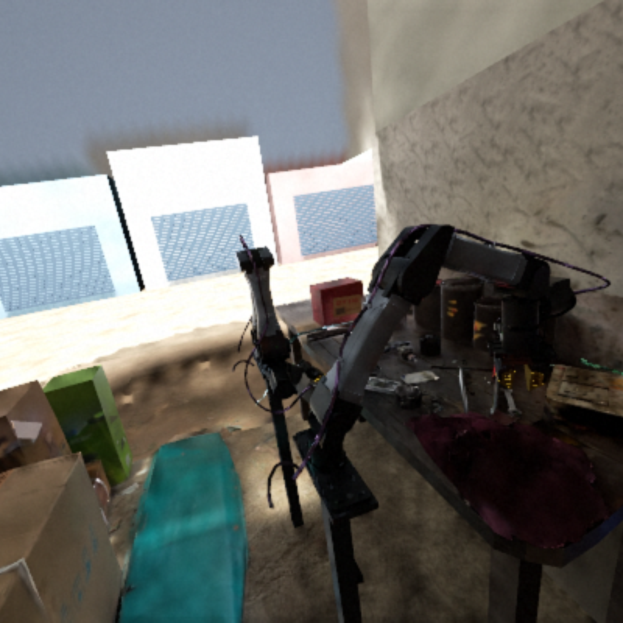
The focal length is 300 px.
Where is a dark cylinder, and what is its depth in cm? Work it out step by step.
Pixel: (463, 307)
Opposite edges: (462, 277), (462, 342)
Apparent size = 342 − 277 = 65 px
Physical size ≈ 21.9 cm
Distance from the camera = focal length × physical size / apparent size = 300 × 21.9 / 65 = 101.1 cm
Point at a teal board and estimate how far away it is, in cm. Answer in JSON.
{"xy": [204, 550], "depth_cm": 114.1}
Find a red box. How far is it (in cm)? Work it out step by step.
Pixel: (341, 302)
Opposite edges: (311, 305), (364, 298)
Apparent size = √((364 − 311)² + (305 − 298)²) = 53 px
Physical size ≈ 22.5 cm
Distance from the camera = focal length × physical size / apparent size = 300 × 22.5 / 53 = 127.4 cm
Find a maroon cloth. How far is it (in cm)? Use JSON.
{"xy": [500, 488], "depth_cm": 44.2}
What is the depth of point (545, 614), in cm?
87.5
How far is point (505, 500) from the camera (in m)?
0.430
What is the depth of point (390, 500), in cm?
129.0
